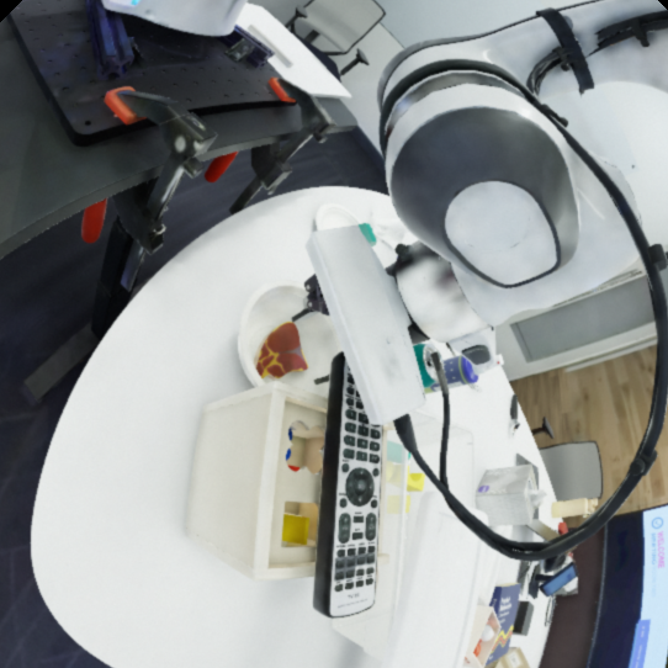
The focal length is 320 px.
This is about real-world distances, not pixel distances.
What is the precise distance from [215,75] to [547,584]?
1618 mm

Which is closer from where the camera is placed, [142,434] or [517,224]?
[517,224]

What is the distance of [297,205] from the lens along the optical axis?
0.523 meters

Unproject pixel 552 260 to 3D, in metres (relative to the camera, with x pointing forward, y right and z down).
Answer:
(0.133, 0.108, -0.038)

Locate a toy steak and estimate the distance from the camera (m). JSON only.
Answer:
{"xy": [277, 343], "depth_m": 0.382}

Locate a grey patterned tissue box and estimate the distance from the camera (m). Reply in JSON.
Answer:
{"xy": [514, 501], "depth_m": 0.584}

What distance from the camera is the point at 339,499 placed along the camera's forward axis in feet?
0.650

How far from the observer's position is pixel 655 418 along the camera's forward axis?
0.070m

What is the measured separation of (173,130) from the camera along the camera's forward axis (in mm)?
168

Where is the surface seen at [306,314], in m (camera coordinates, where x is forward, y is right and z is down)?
(0.366, -0.031, -0.022)

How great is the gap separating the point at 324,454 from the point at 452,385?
0.339m

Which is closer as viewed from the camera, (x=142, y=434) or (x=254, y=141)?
(x=142, y=434)

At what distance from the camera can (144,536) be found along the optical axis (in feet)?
0.732

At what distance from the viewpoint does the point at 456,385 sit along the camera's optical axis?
1.615ft

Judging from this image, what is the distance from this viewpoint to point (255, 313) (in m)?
0.376

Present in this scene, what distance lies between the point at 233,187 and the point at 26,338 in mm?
1138

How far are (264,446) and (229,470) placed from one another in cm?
5.2

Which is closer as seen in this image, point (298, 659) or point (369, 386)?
point (369, 386)

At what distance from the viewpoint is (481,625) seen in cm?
45.1
